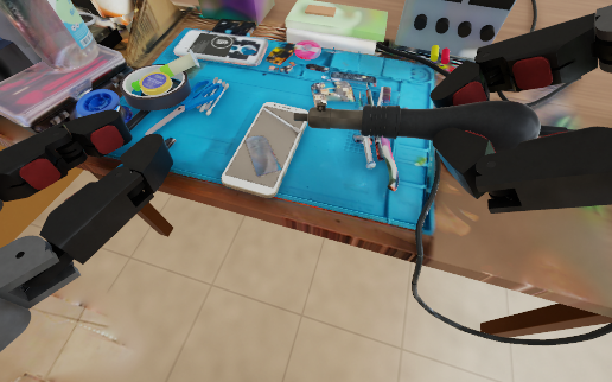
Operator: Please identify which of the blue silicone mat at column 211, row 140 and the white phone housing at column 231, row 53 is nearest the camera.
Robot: the blue silicone mat
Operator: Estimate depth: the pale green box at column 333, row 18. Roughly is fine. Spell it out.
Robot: nineteen inches
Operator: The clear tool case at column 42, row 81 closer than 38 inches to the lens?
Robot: yes
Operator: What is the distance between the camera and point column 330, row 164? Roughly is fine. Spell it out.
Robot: fifteen inches
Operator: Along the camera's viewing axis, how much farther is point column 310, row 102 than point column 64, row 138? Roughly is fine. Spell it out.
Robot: four inches
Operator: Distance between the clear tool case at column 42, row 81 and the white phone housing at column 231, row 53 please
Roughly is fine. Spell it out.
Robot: ten inches
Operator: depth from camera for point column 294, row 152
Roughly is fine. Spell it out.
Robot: fifteen inches
